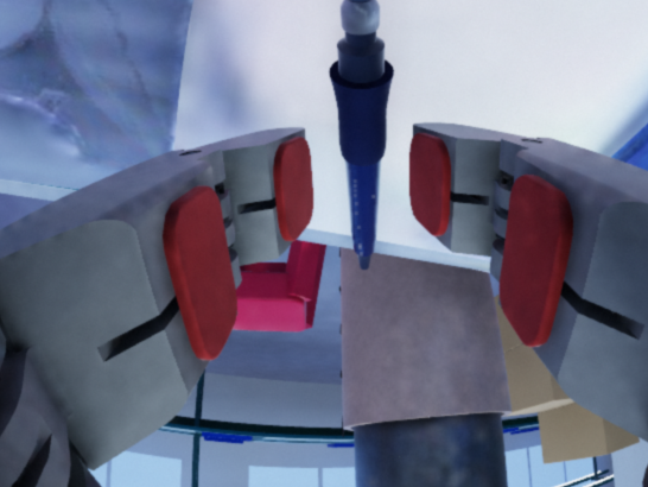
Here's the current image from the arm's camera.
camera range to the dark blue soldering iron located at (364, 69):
0.12 m.
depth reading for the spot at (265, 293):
1.09 m.
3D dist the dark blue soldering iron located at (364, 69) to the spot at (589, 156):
0.08 m.
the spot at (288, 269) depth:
1.13 m.
